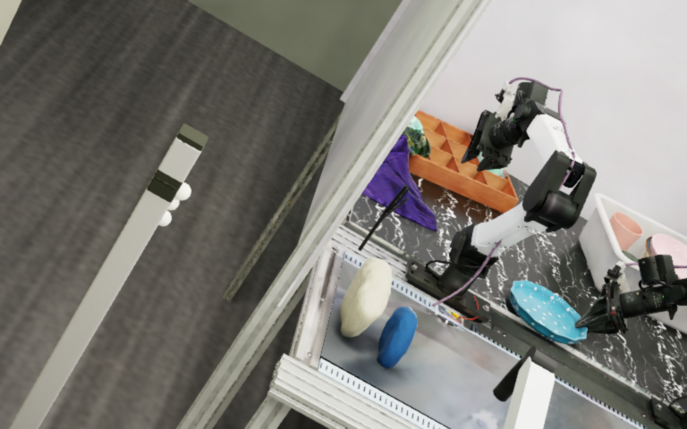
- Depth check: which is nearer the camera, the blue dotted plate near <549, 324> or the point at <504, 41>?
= blue dotted plate near <549, 324>
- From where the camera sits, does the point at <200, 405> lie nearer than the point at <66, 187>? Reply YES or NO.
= YES
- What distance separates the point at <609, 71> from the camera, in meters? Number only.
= 3.21
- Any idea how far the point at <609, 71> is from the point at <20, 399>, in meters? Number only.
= 1.65
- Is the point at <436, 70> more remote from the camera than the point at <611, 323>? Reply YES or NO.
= NO
